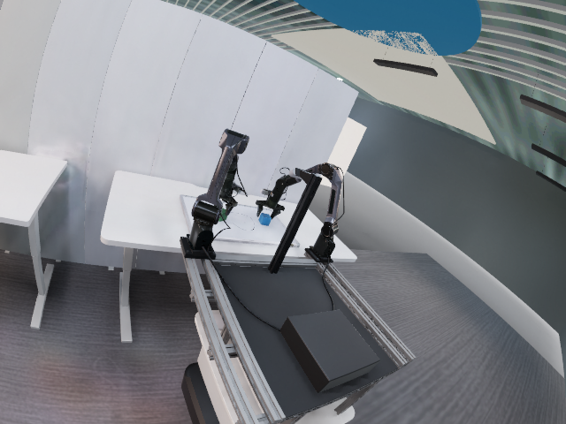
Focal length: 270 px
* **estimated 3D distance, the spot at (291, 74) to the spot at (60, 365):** 211.4 cm
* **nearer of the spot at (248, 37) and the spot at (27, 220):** The spot at (27, 220)
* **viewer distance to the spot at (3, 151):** 91.1 cm
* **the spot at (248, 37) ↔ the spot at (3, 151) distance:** 158.4 cm
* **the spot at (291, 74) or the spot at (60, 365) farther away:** The spot at (291, 74)
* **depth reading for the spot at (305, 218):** 188.1 cm
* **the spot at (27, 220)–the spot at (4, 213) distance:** 12.1 cm
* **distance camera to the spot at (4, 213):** 63.3 cm
